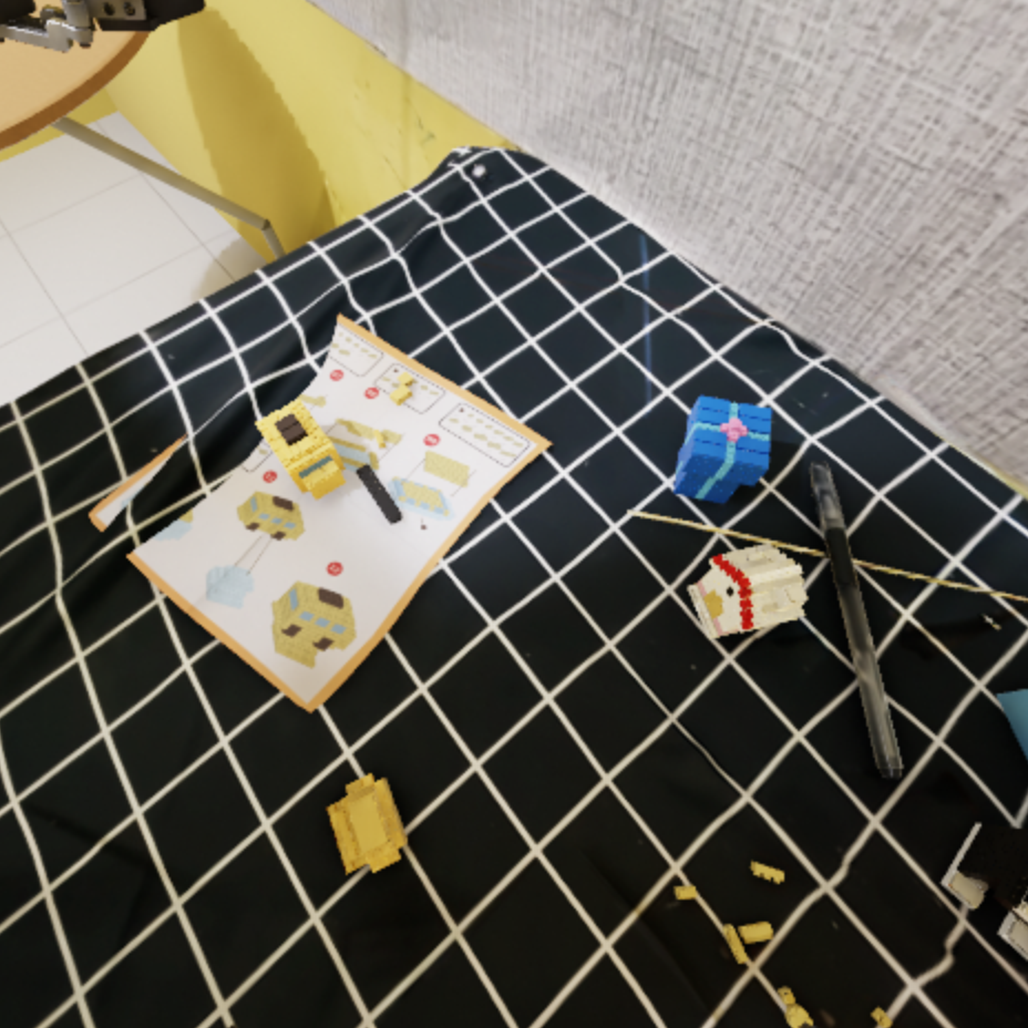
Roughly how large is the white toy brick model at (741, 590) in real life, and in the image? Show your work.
Physical size ≈ 5.1 cm
Edge pixels: (693, 603), (801, 576)
Apparent size = √((801 − 693)² + (603 − 576)²) = 111 px
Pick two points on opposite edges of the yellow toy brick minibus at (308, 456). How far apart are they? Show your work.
Physical size ≈ 5.1 cm
Edge pixels: (277, 410), (332, 491)
Apparent size = √((332 − 277)² + (491 − 410)²) = 98 px
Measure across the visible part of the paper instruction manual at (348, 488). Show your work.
Physical size ≈ 19.2 cm
Edge pixels: (219, 638), (444, 379)
Apparent size = √((444 − 219)² + (638 − 379)²) = 343 px
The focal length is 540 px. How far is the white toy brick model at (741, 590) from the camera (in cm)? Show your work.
Depth = focal length × physical size ÷ apparent size = 540 × 5.1 ÷ 111 = 24.8 cm
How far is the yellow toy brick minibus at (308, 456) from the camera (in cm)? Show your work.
Depth = focal length × physical size ÷ apparent size = 540 × 5.1 ÷ 98 = 28.1 cm
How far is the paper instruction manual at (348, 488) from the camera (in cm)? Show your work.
Depth = focal length × physical size ÷ apparent size = 540 × 19.2 ÷ 343 = 30.2 cm
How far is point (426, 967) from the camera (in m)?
0.213
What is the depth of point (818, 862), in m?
0.224
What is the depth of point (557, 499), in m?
0.297
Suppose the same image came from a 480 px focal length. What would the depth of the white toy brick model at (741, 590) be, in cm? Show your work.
Depth = focal length × physical size ÷ apparent size = 480 × 5.1 ÷ 111 = 22.1 cm
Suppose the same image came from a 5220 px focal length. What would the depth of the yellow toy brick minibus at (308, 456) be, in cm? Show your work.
Depth = focal length × physical size ÷ apparent size = 5220 × 5.1 ÷ 98 = 271.7 cm
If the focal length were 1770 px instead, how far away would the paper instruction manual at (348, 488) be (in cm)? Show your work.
Depth = focal length × physical size ÷ apparent size = 1770 × 19.2 ÷ 343 = 99.1 cm
